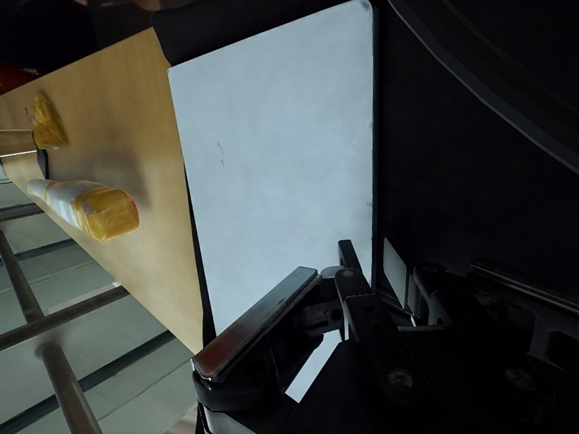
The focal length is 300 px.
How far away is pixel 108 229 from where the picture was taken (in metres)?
0.40

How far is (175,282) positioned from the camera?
0.46m

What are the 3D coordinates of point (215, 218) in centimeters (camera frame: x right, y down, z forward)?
(-7.0, 0.1, 28.0)

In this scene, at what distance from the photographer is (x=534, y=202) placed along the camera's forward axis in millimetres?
111

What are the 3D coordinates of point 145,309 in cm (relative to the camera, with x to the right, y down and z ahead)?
(-37.7, 24.3, 77.5)

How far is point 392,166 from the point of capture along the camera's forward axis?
0.16 metres

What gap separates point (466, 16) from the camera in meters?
0.12

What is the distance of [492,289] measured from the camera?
10.7 centimetres

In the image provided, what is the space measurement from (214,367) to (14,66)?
2.00 m

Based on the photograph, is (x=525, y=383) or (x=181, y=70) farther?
(x=181, y=70)

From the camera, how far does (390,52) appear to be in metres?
0.14

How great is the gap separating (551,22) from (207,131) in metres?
0.22

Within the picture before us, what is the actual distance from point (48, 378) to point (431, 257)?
840 millimetres

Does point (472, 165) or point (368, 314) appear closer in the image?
point (368, 314)

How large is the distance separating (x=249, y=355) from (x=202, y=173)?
21.7 cm

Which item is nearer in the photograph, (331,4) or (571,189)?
(571,189)

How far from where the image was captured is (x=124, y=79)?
0.38 m
